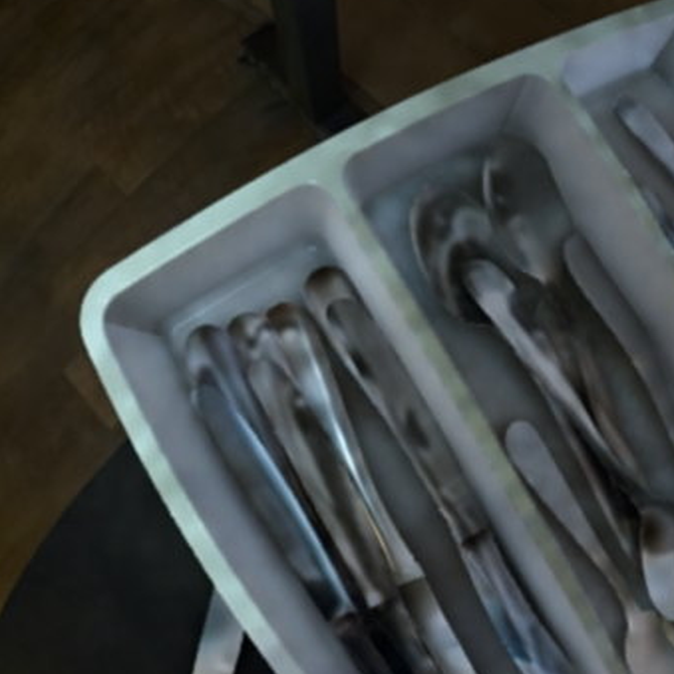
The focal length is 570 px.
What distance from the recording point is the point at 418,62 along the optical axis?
1.011 meters

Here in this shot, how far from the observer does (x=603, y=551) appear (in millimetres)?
195

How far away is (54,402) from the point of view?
38.26 inches

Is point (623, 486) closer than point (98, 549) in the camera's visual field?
Yes

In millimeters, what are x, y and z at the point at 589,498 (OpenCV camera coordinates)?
(101, 65, 205)

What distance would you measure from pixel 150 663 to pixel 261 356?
0.469 ft

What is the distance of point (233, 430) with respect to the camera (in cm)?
20.7

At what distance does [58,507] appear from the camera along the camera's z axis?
0.947 m

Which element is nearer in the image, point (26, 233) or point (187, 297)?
point (187, 297)

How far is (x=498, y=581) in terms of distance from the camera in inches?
7.65

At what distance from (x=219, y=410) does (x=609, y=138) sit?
20.3 cm

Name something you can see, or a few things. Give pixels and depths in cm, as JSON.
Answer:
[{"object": "metal cutlery", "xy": [667, 150], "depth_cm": 21.7}, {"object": "spoon", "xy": [667, 569], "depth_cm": 17.6}]

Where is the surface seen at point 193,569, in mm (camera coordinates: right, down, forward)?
(-59, 94, 213)

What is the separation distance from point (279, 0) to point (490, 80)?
634mm

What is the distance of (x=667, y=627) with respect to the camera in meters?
0.185

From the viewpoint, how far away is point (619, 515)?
0.637 ft

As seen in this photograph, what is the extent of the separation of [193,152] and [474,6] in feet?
2.125

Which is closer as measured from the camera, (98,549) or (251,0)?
(98,549)
